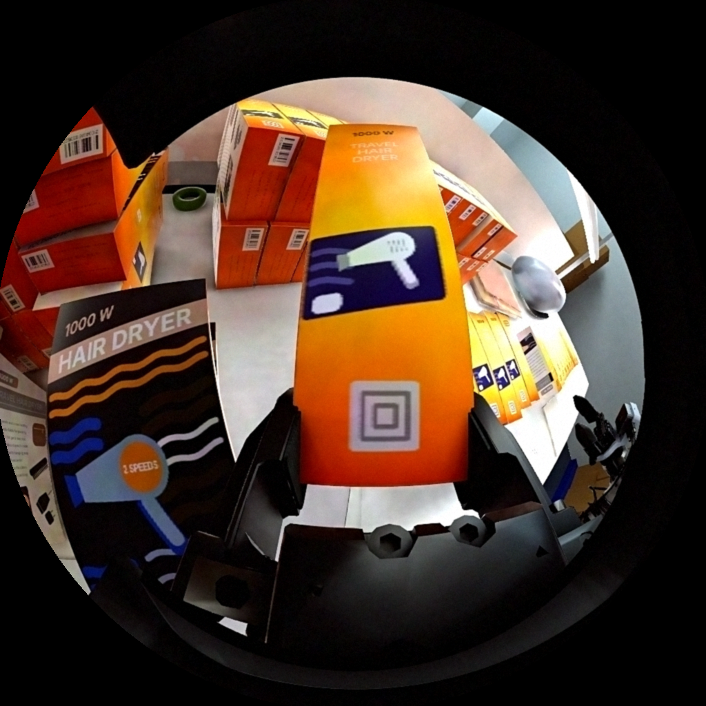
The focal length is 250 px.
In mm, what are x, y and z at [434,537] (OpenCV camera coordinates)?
(9, 21, 21)

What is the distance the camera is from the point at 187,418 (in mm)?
97

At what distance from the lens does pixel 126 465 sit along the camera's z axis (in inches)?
2.82

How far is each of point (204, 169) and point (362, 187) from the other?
0.492 m

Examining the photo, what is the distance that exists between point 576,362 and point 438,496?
0.898 metres

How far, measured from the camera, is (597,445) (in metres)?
0.233

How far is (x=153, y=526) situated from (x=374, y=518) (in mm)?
260

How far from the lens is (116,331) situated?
0.301 ft

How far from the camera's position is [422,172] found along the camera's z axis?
0.301 feet

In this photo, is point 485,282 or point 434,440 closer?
point 434,440

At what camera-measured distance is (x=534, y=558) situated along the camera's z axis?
0.62 inches

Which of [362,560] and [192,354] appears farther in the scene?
[192,354]

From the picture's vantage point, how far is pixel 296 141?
168 millimetres

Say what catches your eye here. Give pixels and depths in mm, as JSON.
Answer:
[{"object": "orange box", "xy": [401, 263], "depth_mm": 79}]

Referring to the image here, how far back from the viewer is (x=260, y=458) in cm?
5.1

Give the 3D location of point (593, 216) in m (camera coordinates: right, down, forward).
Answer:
(0.647, -0.367, 0.363)

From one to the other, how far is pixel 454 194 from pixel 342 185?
1.061 ft
